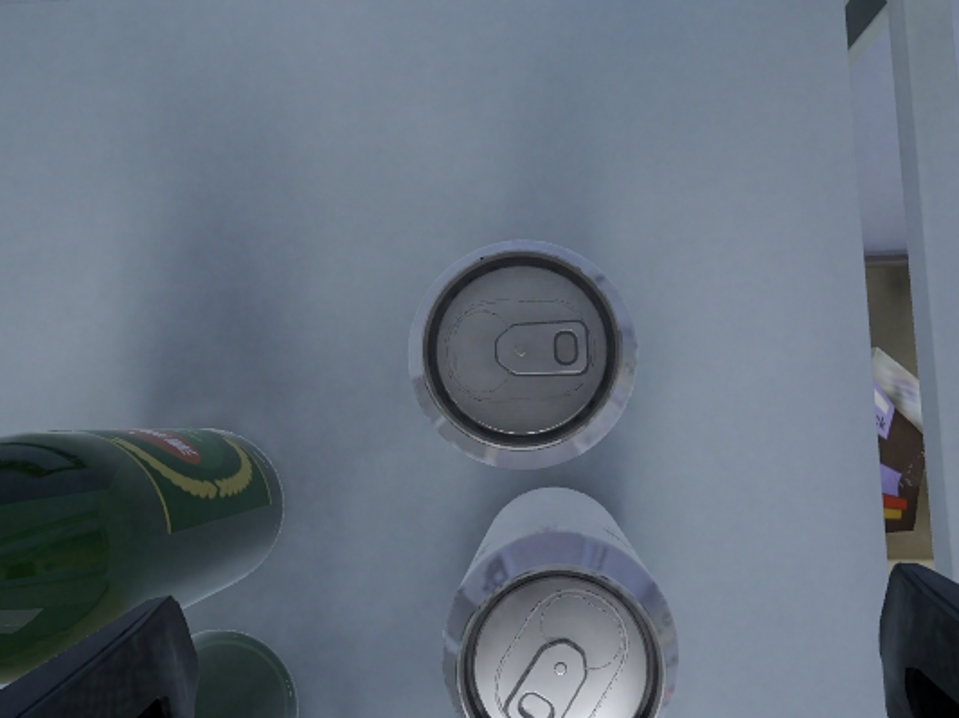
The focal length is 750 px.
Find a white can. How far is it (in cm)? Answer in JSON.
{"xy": [528, 398], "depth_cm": 20.4}
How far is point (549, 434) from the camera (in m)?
0.20
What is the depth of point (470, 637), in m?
0.20
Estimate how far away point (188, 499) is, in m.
0.27
